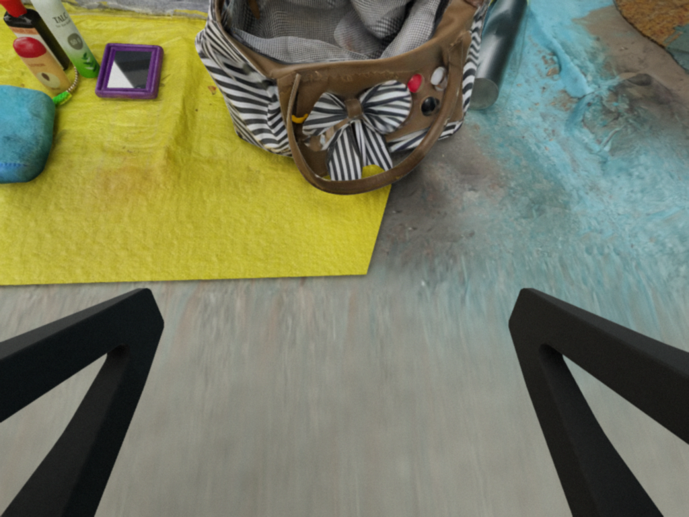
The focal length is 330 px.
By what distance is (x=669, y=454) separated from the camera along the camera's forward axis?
1.451 ft

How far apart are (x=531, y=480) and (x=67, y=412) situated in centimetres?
55.4

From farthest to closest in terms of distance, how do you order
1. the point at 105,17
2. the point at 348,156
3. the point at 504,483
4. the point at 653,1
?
the point at 653,1 → the point at 105,17 → the point at 348,156 → the point at 504,483

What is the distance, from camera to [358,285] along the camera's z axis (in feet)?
1.57

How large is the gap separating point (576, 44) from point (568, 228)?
421 mm

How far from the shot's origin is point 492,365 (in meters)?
0.46

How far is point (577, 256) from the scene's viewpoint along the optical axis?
53.9 centimetres

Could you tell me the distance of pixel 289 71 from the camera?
0.39m

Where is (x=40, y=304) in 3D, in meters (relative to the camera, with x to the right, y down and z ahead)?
(-0.379, 0.057, 0.412)

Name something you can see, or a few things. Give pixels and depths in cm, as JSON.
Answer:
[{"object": "purple framed mirror", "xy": [122, 75], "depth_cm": 54.7}, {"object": "white green cylindrical container", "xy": [84, 66], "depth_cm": 52.4}, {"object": "peach-orange bottle", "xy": [46, 64], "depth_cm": 48.2}]

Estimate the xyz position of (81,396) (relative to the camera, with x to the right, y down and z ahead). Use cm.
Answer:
(-30.3, 15.9, 38.1)

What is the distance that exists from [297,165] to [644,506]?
0.43m

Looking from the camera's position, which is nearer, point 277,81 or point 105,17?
point 277,81

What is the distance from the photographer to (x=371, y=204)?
0.52m

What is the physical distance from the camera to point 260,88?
0.44 m

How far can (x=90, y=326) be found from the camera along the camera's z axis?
2.68 inches

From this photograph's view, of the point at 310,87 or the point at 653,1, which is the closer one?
the point at 310,87

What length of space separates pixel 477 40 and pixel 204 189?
465 mm
